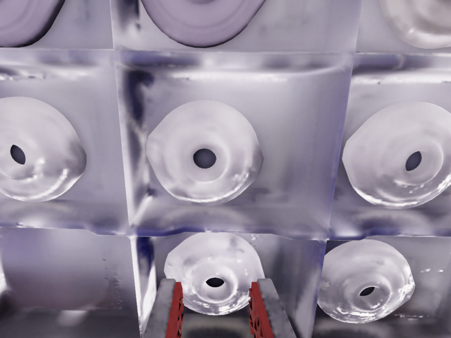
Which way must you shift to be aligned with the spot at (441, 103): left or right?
right

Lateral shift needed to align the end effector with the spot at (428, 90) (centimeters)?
right: 7.5 cm

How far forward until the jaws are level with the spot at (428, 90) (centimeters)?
roughly 0.9 cm

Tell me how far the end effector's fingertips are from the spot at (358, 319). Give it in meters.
roughly 0.065 m

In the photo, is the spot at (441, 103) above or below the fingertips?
above

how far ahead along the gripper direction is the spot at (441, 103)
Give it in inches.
roughly 0.4 in

